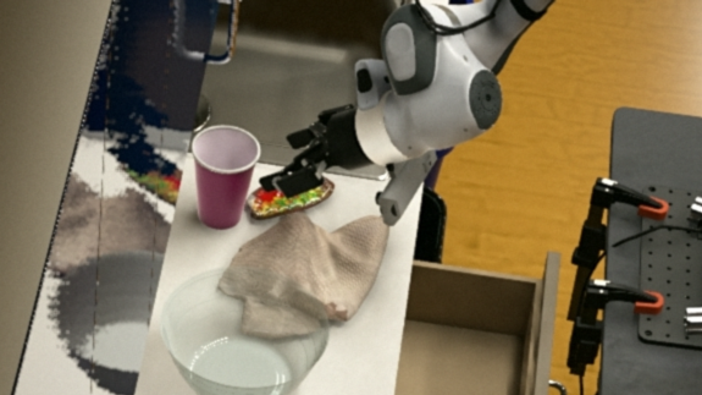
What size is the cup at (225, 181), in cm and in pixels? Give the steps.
Real size ≈ 13.5 cm
Endpoints: (225, 126), (225, 229)
Size in pixels = 229 - 126 = 103 px
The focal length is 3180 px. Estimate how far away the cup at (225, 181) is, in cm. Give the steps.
Distance from the camera = focal length · real size / size in pixels = 3180 · 13.5 / 103 = 416.8 cm
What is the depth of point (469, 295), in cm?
424.7
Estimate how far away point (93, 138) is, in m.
2.337
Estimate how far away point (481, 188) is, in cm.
552.3
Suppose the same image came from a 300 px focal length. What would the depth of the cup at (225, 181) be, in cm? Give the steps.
Distance from the camera = focal length · real size / size in pixels = 300 · 13.5 / 103 = 39.3 cm
